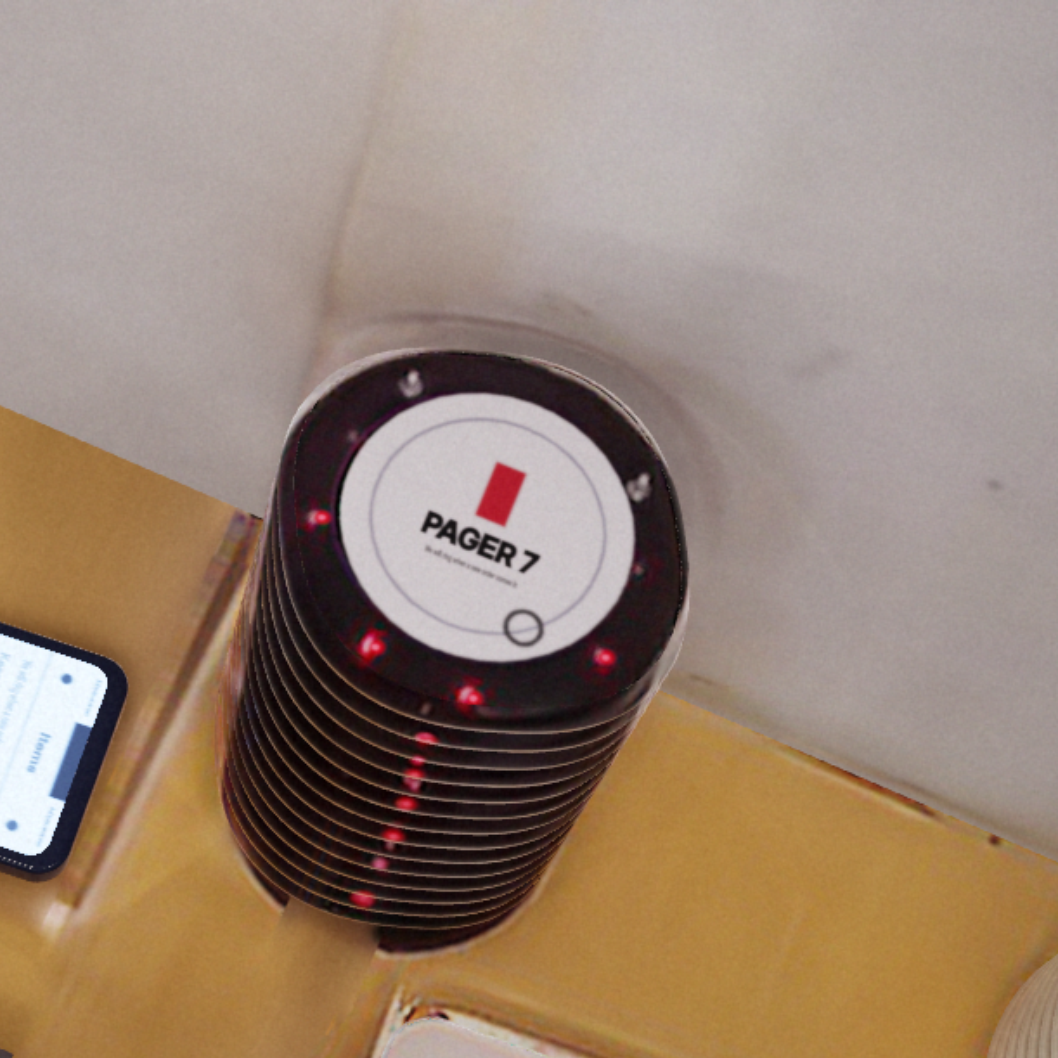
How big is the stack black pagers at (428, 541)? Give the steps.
True size ≈ 9.8 cm
Endpoints: (280, 541), (685, 541)
Size in the image = 685 − 280 = 405 px
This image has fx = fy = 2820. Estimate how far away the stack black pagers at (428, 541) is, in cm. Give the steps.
Distance = focal length × true size / size in the image = 2820 × 9.8 / 405 = 68.2 cm
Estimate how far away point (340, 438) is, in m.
0.683
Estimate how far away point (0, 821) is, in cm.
82.1
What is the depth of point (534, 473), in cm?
68.5
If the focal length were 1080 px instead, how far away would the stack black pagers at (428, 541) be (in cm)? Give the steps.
Distance = focal length × true size / size in the image = 1080 × 9.8 / 405 = 26.1 cm
